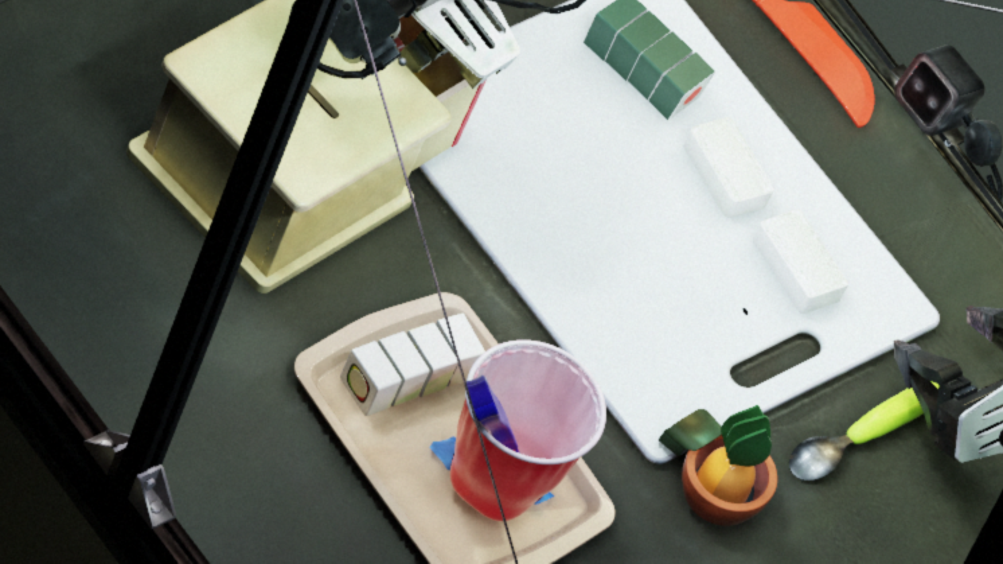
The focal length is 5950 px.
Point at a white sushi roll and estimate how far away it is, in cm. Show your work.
Position in the image: (377, 377)
Edge pixels: (351, 350), (389, 407)
Size in pixels = sqrt((389 - 351)^2 + (407 - 350)^2) = 69 px
Actual size: about 5.1 cm
Depth = focal length * actual size / size in pixels = 5950 * 5.1 / 69 = 439.8 cm
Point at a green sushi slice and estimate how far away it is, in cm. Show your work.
Position in the image: (655, 58)
Edge pixels: (634, 87), (681, 39)
Size in pixels = sqrt((681 - 634)^2 + (87 - 39)^2) = 67 px
Actual size: about 5.0 cm
Depth = focal length * actual size / size in pixels = 5950 * 5.0 / 67 = 444.0 cm
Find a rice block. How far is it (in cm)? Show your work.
Position in the image: (791, 267)
Edge pixels: (772, 218), (828, 305)
Size in pixels = sqrt((828 - 772)^2 + (305 - 218)^2) = 103 px
Actual size: about 7.6 cm
Depth = focal length * actual size / size in pixels = 5950 * 7.6 / 103 = 439.0 cm
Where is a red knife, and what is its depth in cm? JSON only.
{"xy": [810, 31], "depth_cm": 450.0}
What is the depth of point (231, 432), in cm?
412.3
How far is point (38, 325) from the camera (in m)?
4.127
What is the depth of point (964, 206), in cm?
445.0
